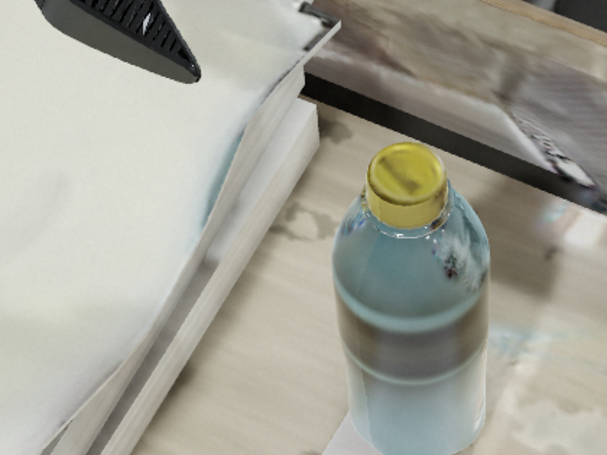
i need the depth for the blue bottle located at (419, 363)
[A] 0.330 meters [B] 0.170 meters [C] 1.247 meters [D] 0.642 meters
D
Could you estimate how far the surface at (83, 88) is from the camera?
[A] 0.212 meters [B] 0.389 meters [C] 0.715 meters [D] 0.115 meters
C
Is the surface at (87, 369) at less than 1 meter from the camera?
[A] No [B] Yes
B
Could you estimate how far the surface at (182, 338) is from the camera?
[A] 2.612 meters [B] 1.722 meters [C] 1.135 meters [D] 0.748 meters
D
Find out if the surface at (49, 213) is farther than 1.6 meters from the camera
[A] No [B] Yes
A
